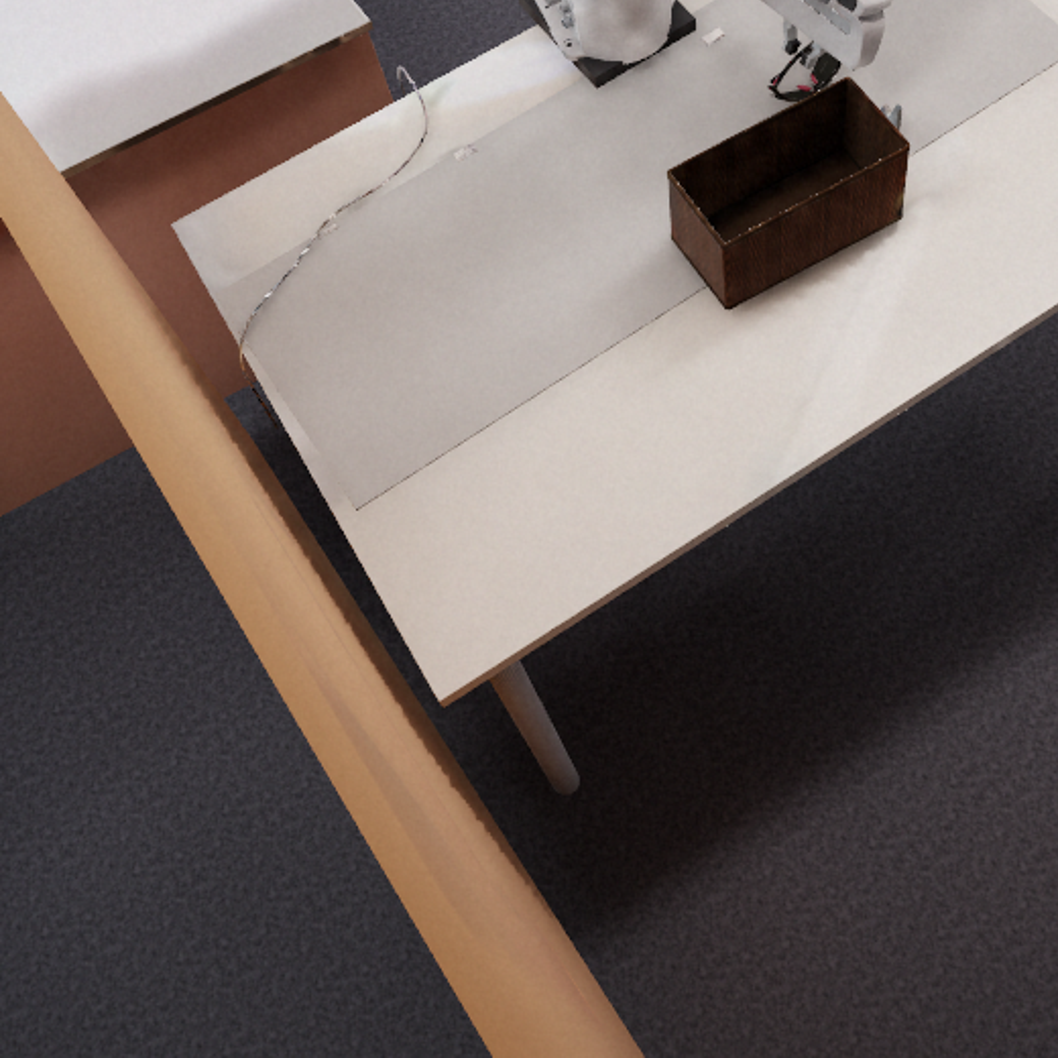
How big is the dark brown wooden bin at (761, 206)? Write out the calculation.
True span: about 30.8 cm
Opposite edges: (679, 249), (901, 133)
Span in the image = sqrt((901 - 679)^2 + (249 - 133)^2) = 250 px
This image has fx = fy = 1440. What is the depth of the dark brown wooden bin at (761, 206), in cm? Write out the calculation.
Distance = focal length * true span / span in the image = 1440 * 30.8 / 250 = 177.4 cm
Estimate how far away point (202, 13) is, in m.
2.147
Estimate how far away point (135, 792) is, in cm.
233.5
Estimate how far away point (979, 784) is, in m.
2.235
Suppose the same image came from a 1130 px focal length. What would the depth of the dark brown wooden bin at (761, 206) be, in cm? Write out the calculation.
Distance = focal length * true span / span in the image = 1130 * 30.8 / 250 = 139.2 cm
